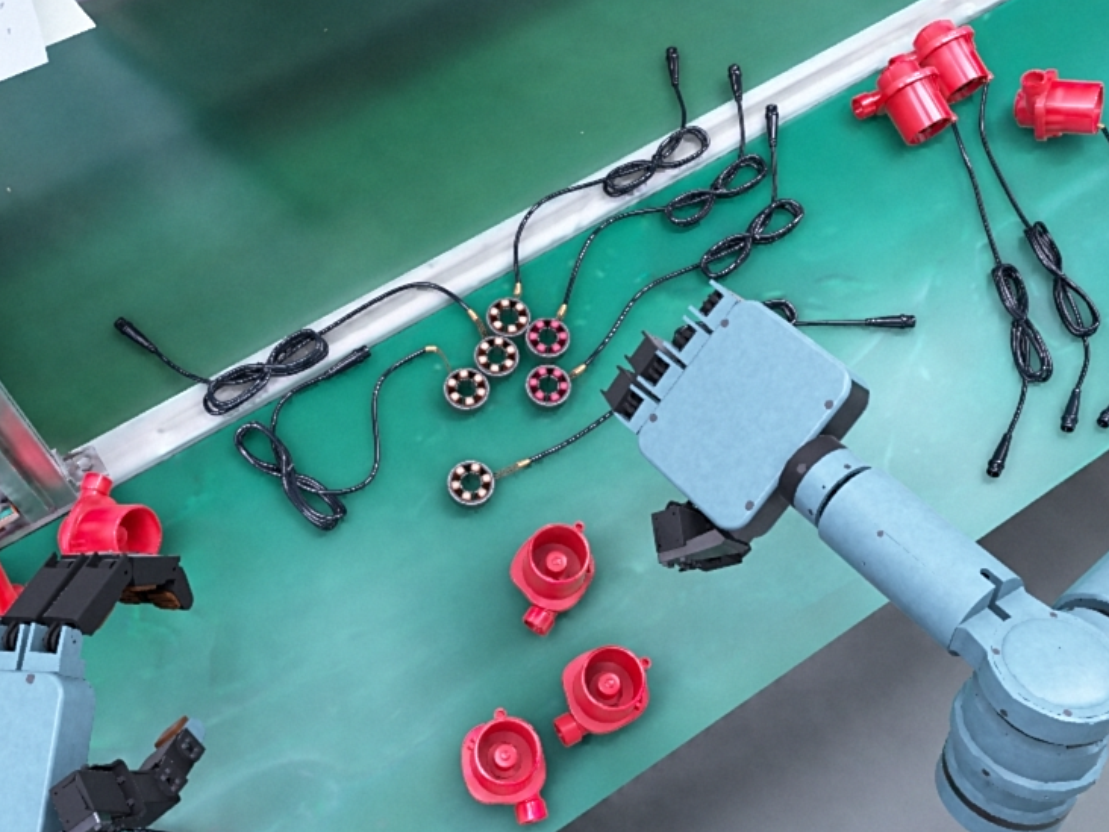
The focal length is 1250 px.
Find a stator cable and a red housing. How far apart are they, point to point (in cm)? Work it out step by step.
Stator cable: pixel (258, 375), depth ≈ 99.0 cm
Red housing: pixel (1082, 102), depth ≈ 108.4 cm
Offset in the image plane ≈ 73.4 cm
Depth offset = 108.4 - 99.0 = 9.4 cm
Straight-line distance = √(offset in the image plane² + depth offset²) = √(73.4² + 9.4²) = 74.0 cm
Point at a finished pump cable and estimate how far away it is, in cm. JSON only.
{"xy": [1052, 252], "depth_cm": 108.1}
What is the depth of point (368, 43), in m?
1.161
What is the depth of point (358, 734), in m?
0.892
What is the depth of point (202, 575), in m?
0.935
